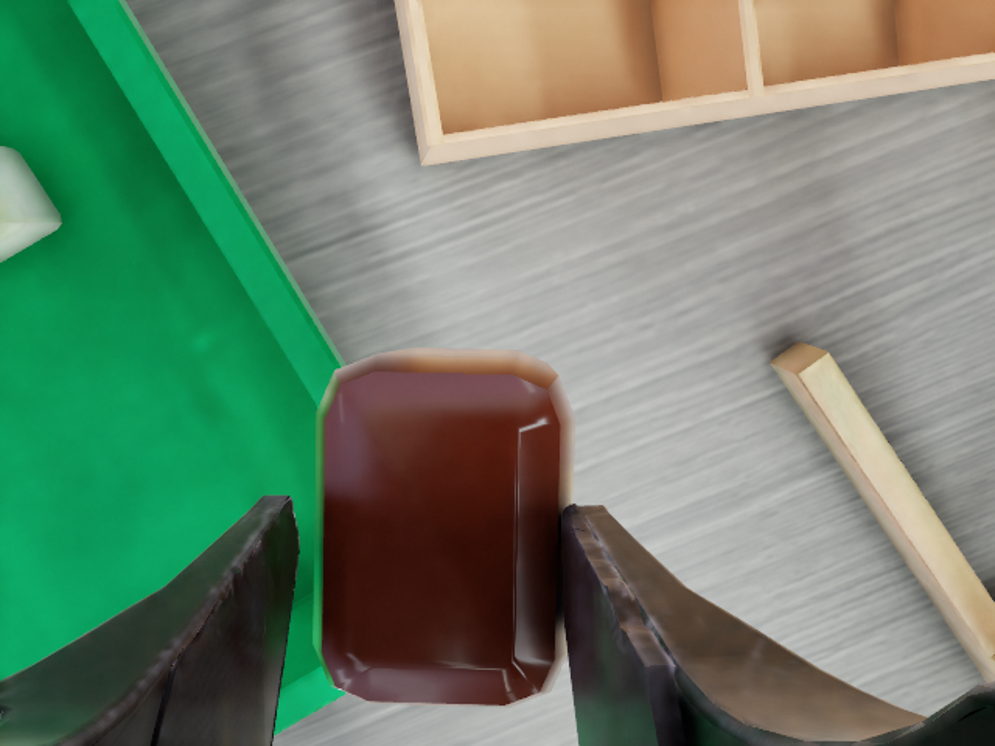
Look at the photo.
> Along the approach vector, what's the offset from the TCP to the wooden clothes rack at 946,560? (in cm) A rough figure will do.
9 centimetres
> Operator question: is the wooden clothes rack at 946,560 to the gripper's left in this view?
nope
